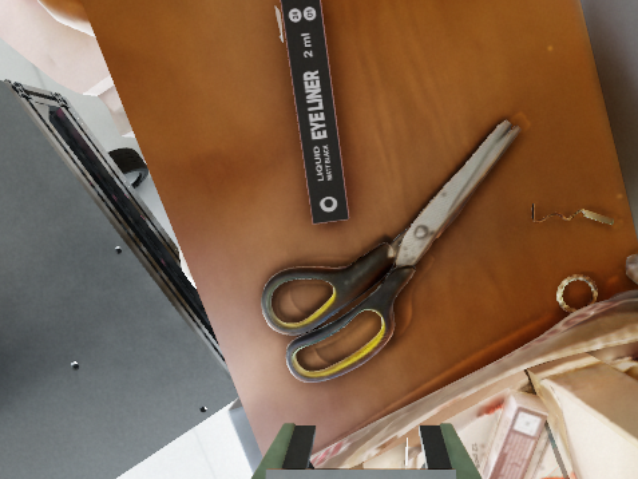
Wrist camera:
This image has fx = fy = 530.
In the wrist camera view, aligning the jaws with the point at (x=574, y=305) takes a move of one hundred thirty-one millimetres to the right and twenty-two millimetres up.
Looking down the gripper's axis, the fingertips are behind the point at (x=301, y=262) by one hundred fifty-nine millimetres.
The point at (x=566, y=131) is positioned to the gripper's right.
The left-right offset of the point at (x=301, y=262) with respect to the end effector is forty-four millimetres to the left.
